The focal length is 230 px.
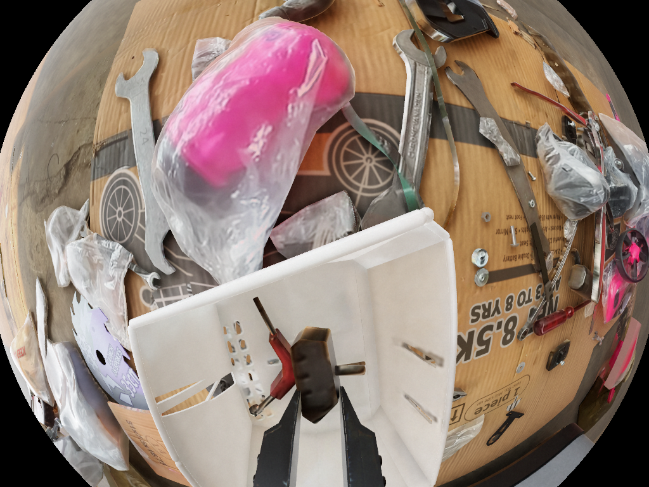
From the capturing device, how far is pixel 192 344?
0.363 feet

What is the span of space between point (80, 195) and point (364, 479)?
41.6 centimetres

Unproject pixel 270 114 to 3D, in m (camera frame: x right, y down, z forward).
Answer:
(-0.030, -0.072, 0.114)

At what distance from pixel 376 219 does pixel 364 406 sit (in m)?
0.173

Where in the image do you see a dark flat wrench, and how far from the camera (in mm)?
[520,188], 187 mm

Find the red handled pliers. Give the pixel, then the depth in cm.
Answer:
(517,85), 16.7 cm

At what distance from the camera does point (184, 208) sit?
14.1 centimetres

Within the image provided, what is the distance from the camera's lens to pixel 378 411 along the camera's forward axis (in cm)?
18.3

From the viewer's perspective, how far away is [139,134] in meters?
0.165

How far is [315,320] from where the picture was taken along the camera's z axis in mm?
174

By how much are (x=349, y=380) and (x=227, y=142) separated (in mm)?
202

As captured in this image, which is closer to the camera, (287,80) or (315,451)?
(287,80)

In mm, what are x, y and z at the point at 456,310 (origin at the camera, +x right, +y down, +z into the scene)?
(58, 30, 89)

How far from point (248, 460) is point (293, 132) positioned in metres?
0.247

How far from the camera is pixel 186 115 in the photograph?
108mm

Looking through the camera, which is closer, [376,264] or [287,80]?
[287,80]

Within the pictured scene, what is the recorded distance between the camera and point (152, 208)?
0.572ft

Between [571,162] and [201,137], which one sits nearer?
[201,137]

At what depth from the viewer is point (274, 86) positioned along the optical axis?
0.345ft
